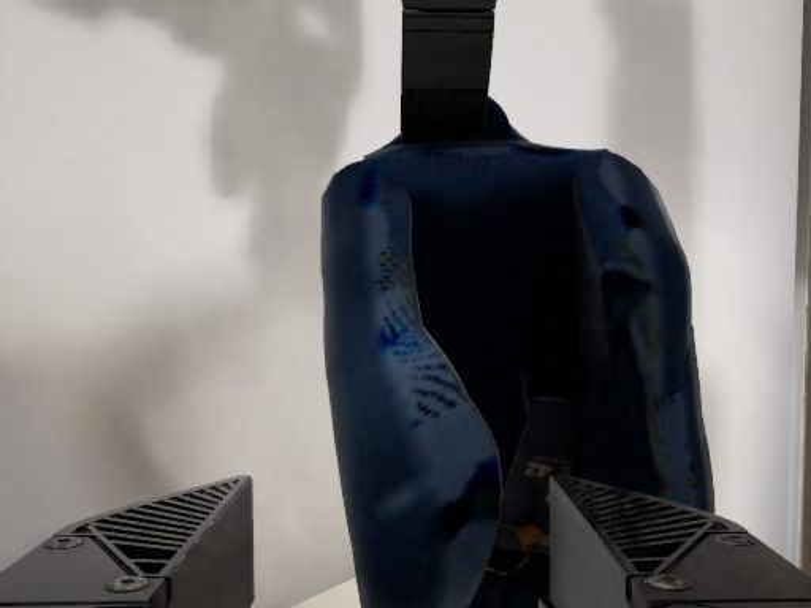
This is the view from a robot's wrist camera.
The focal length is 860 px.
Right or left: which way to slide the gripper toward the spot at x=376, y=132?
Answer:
left
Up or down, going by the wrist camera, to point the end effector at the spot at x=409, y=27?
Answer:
up
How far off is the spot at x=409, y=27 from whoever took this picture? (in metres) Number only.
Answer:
0.245
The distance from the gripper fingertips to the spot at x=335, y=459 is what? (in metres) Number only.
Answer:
0.376
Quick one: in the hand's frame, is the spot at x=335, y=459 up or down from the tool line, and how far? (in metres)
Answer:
down 0.057
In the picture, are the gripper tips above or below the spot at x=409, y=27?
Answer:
below
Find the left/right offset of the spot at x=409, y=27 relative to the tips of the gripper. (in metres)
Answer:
right 0.002
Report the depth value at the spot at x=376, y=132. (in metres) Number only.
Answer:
0.535
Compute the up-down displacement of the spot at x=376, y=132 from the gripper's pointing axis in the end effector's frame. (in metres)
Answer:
up 0.152
